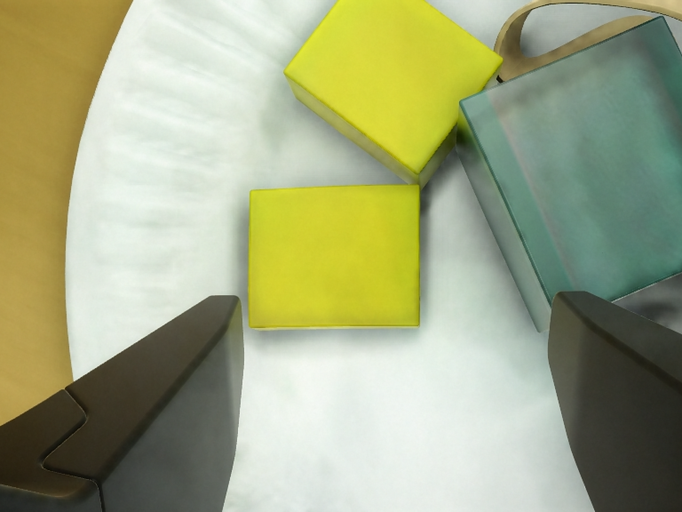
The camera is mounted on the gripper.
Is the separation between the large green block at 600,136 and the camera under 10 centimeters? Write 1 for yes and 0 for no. 0
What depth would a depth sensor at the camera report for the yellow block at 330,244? 15.7 centimeters.
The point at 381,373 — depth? 16.5 centimeters.
